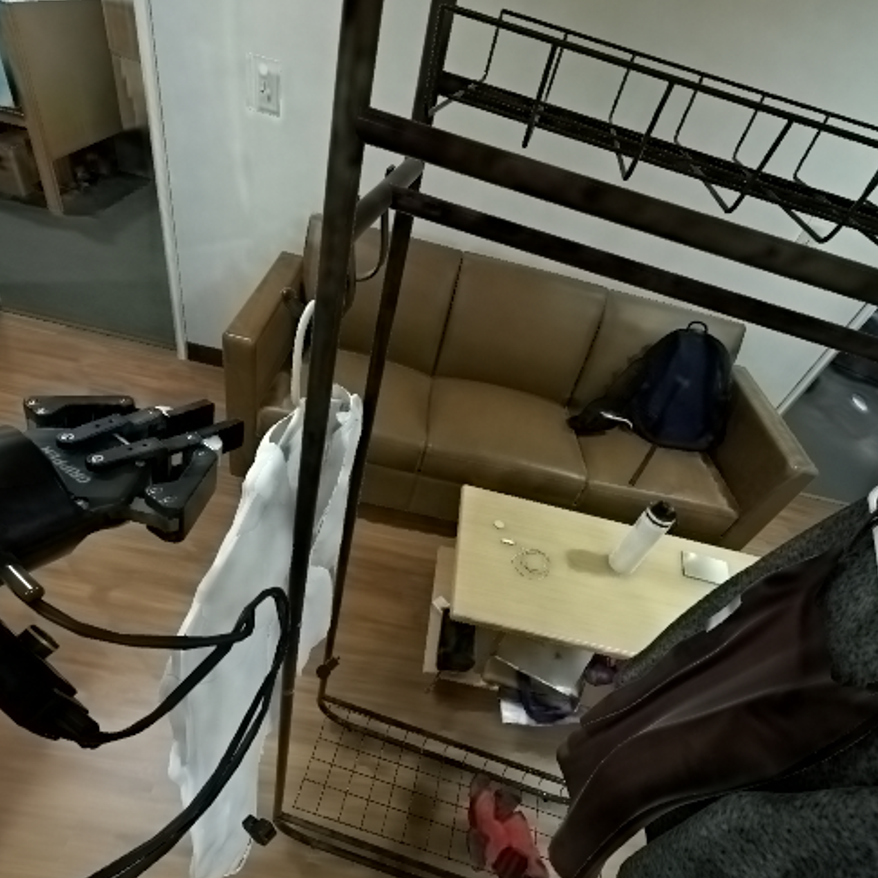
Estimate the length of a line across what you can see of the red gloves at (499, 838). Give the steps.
Actual size ≈ 15.9 cm
Edge pixels: (468, 851), (528, 828)
Apparent size = √((528 − 468)² + (851 − 828)²) = 64 px
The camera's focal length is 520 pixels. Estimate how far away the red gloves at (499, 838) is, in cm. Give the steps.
Depth = focal length × actual size / apparent size = 520 × 15.9 / 64 = 129.2 cm
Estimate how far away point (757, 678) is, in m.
0.64
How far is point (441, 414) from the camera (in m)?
1.95
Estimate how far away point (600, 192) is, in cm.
27.1
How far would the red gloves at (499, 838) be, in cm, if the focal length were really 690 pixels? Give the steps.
Depth = focal length × actual size / apparent size = 690 × 15.9 / 64 = 171.4 cm
